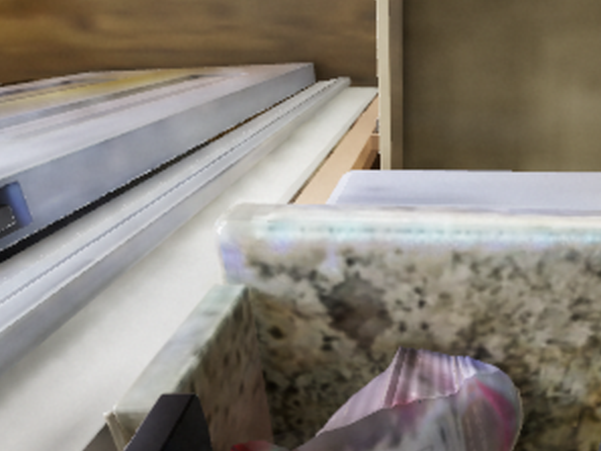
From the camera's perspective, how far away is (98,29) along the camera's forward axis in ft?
4.00

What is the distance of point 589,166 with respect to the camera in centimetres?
59.6

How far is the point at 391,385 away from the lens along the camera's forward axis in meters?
0.23

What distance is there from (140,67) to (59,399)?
43.24 inches

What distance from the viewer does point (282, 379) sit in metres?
0.30

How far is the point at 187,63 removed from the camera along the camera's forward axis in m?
1.20

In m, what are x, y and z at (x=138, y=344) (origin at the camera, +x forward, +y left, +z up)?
(0.241, 0.067, -0.054)

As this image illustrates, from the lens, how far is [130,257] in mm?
320

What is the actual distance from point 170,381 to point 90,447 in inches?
1.37

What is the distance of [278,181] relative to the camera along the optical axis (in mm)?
484

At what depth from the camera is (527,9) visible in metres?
0.57

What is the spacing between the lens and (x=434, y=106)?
2.045 feet

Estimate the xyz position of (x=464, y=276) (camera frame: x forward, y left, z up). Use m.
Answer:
(0.250, -0.082, -0.025)

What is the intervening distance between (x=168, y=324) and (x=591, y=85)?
0.54 meters

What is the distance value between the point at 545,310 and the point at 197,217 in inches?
9.91

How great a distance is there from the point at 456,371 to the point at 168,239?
205mm

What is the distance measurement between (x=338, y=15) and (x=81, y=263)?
3.011 ft

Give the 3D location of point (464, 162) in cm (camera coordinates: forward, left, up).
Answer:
(63.4, -20.3, 7.3)
